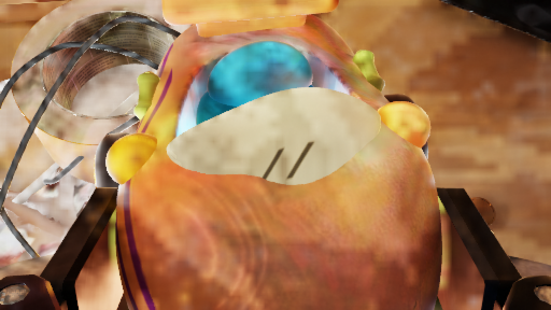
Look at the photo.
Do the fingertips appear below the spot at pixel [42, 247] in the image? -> No.
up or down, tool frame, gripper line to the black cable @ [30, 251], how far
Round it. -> 10 cm down.
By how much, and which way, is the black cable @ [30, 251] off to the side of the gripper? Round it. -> 13 cm to the left.
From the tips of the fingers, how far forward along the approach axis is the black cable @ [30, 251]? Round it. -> 13 cm.
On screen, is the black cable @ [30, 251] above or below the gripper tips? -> Below.
